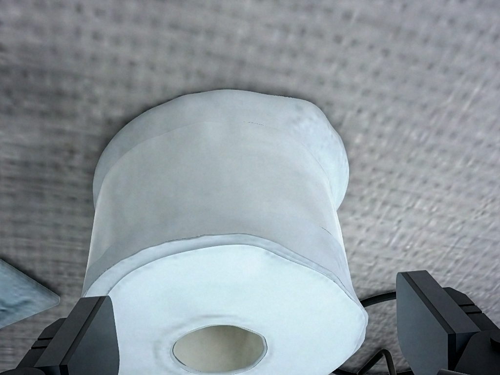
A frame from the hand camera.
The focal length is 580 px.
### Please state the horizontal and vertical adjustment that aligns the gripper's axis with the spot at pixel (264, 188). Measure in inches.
right by 0.2 in and up by 0.6 in

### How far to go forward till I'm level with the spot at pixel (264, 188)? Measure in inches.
3.1 in

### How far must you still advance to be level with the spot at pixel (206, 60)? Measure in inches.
4.9 in

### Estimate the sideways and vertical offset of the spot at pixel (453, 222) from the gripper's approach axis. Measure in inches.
right by 4.9 in and down by 1.2 in

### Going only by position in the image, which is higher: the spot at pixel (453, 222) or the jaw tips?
the spot at pixel (453, 222)

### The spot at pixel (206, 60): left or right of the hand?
left

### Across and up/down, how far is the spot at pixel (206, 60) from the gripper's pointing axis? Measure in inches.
left by 0.7 in and up by 2.6 in

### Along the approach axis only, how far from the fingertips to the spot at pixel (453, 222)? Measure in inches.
7.6 in

